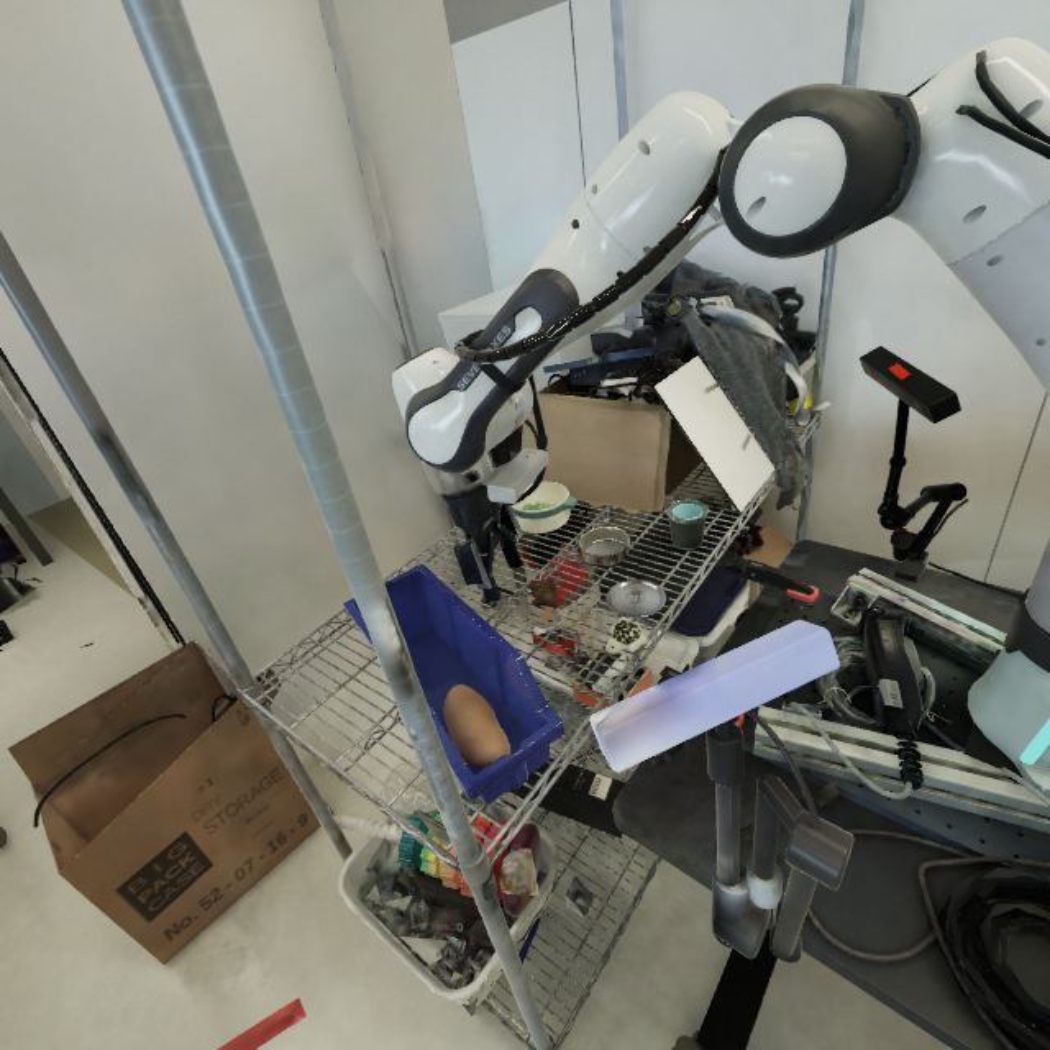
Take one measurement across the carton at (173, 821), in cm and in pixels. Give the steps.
Physical size: about 57.8 cm
Edge pixels: (98, 695), (226, 910)
Apparent size = sqrt((226 - 98)^2 + (910 - 695)^2) = 250 px
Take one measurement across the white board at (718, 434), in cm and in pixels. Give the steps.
Physical size: about 29.8 cm
Edge pixels: (676, 372), (757, 491)
Apparent size = sqrt((757 - 676)^2 + (491 - 372)^2) = 144 px
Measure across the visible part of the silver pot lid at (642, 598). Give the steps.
Physical size: about 9.8 cm
Edge pixels: (607, 598), (665, 598)
Apparent size = 665 - 607 = 58 px
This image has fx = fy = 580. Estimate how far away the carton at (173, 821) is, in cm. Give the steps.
Distance = focal length * physical size / apparent size = 580 * 57.8 / 250 = 134.1 cm
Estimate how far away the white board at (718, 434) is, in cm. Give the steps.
Distance = focal length * physical size / apparent size = 580 * 29.8 / 144 = 120.0 cm
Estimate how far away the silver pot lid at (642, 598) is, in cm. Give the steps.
Distance = focal length * physical size / apparent size = 580 * 9.8 / 58 = 98.0 cm
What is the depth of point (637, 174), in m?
0.469
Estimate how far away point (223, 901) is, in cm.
133.5
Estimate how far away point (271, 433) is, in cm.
153.8
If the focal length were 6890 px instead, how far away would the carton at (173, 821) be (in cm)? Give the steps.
Distance = focal length * physical size / apparent size = 6890 * 57.8 / 250 = 1593.0 cm
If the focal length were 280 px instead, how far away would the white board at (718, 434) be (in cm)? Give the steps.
Distance = focal length * physical size / apparent size = 280 * 29.8 / 144 = 57.9 cm
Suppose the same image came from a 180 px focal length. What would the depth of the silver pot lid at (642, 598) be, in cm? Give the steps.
Distance = focal length * physical size / apparent size = 180 * 9.8 / 58 = 30.4 cm
